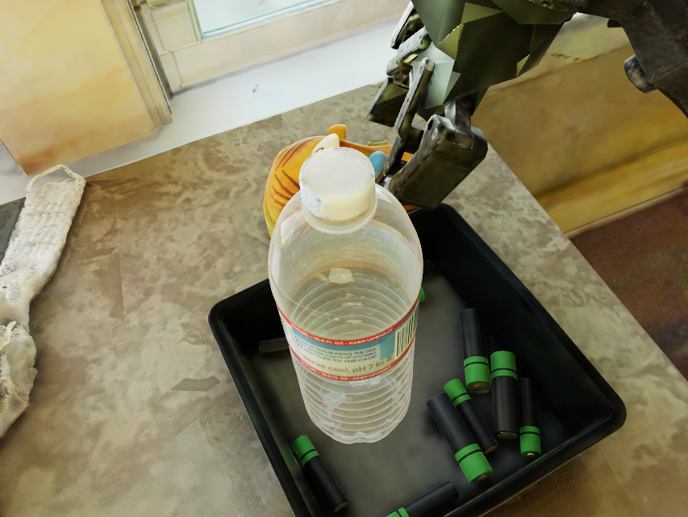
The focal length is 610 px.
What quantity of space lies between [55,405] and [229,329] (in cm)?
12.7

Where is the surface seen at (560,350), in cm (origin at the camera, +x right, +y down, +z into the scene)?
(11.7, 5.0, 33.5)

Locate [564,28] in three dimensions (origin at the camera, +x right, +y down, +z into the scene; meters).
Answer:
(0.237, -0.246, 0.663)

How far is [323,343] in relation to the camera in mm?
247

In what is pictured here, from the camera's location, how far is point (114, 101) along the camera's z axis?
0.551m

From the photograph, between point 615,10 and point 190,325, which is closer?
point 615,10

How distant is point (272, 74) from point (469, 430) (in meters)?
0.438

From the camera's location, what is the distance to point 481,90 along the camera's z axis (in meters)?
0.307

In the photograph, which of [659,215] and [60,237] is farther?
[659,215]

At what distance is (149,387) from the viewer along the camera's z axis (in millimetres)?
386

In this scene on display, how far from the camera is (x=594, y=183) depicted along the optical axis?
1.033 meters

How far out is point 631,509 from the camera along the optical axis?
33.0cm

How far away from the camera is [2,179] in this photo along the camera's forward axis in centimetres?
57.5

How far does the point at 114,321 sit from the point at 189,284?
0.057 metres

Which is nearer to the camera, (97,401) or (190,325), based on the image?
(97,401)

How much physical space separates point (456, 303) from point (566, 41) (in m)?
0.470

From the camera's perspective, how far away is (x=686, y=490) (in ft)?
1.097
